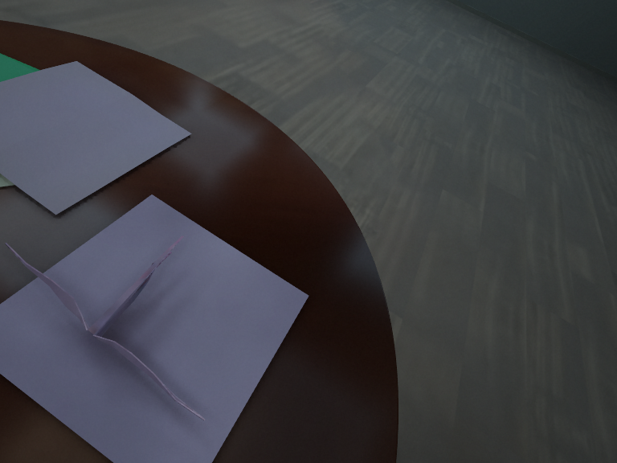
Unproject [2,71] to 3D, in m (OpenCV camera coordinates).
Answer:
(-0.275, -0.143, 0.296)

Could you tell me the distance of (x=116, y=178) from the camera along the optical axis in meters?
0.271

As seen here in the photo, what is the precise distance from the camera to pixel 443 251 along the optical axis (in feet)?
4.347

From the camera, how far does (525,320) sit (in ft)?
4.064

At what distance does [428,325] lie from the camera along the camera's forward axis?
3.532 feet

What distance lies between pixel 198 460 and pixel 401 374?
0.856 meters

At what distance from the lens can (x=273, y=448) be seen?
0.634 ft

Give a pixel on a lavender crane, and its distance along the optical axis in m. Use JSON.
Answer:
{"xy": [99, 327], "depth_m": 0.169}

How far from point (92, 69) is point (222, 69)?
55.96 inches

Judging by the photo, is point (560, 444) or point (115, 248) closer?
point (115, 248)

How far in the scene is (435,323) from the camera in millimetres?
1091

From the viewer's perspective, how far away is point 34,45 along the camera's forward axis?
34.2cm

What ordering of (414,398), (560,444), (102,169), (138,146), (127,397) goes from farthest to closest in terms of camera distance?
(560,444) > (414,398) > (138,146) > (102,169) > (127,397)

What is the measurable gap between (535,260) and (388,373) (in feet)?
4.886

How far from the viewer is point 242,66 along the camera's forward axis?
171.3cm

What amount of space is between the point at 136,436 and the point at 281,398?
81 mm

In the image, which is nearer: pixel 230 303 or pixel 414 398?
pixel 230 303

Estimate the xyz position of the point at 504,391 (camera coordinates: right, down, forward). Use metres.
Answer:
(0.529, 0.436, 1.023)

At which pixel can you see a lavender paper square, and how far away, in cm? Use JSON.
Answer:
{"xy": [67, 145], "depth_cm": 26.8}
